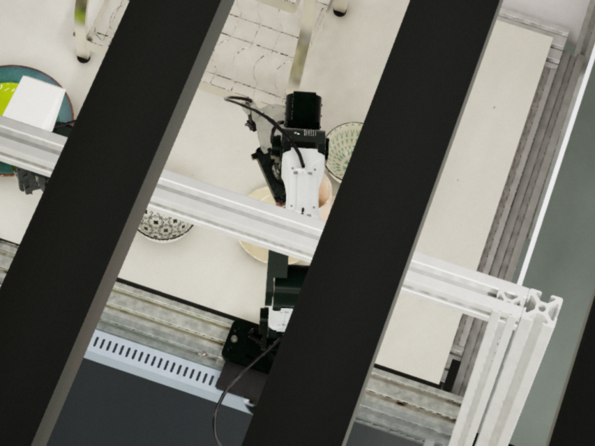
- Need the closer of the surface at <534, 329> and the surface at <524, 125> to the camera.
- The surface at <534, 329>.
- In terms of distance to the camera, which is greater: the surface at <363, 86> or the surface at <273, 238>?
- The surface at <363, 86>.
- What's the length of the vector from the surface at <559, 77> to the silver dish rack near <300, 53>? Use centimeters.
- 54 cm.
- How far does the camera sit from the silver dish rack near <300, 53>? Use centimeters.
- 352 cm.
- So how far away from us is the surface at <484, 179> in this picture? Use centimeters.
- 366 cm.
